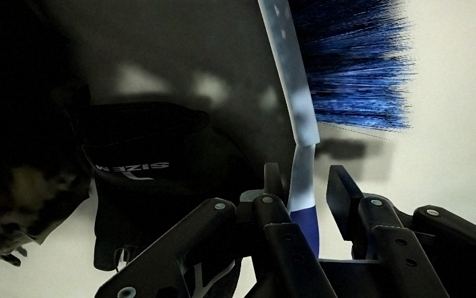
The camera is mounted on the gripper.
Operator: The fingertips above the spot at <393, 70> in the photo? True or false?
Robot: false
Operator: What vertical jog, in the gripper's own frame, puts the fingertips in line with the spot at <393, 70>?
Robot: up: 5.6 centimeters
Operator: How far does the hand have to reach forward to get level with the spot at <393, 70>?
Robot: 0.6 centimeters
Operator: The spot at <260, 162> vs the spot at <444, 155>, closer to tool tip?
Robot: the spot at <260, 162>
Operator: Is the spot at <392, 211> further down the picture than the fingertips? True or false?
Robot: true
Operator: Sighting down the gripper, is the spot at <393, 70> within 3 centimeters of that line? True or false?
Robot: false
